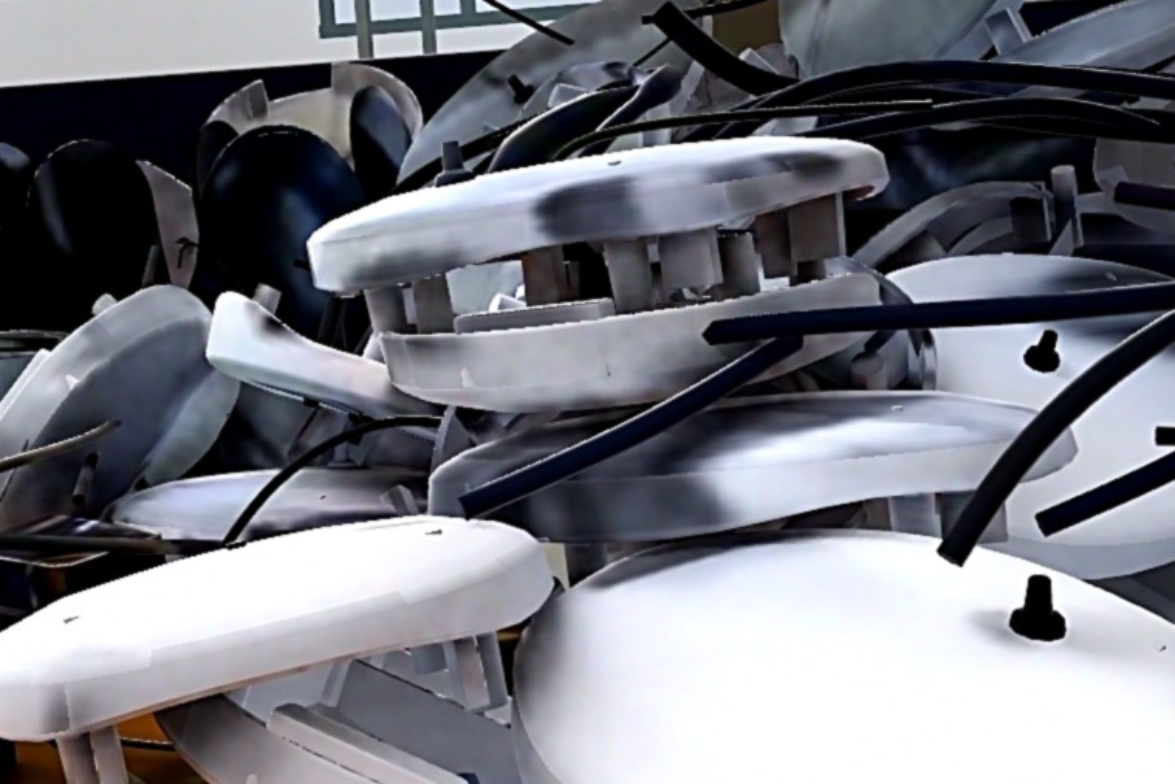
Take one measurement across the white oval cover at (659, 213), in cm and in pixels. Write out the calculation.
Real span: about 12.6 cm
Endpoints: (308, 249), (879, 192)
Apparent span = sqrt((879 - 308)^2 + (249 - 192)^2) = 574 px
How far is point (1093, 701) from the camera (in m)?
0.279
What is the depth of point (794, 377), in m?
0.455
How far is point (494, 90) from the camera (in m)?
0.672
